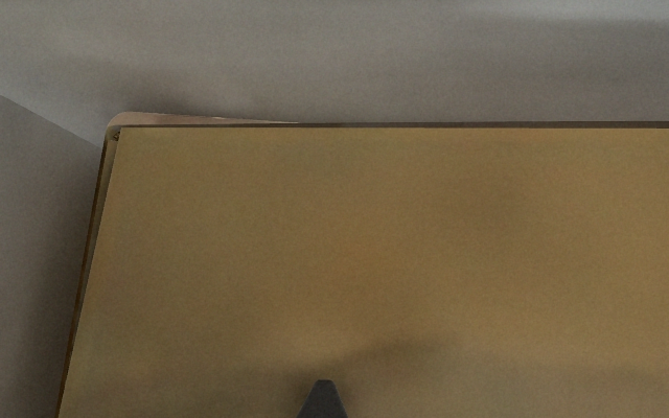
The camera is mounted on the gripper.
Gripper tips nearest to the surface at (315, 325) or the surface at (658, 190)?
the surface at (315, 325)
gripper pushed 1 cm where it points... still short of the surface at (624, 252)?
yes
sideways offset the surface at (624, 252) vs gripper
(Unit: centimeters) No need to be exact.
right 9 cm
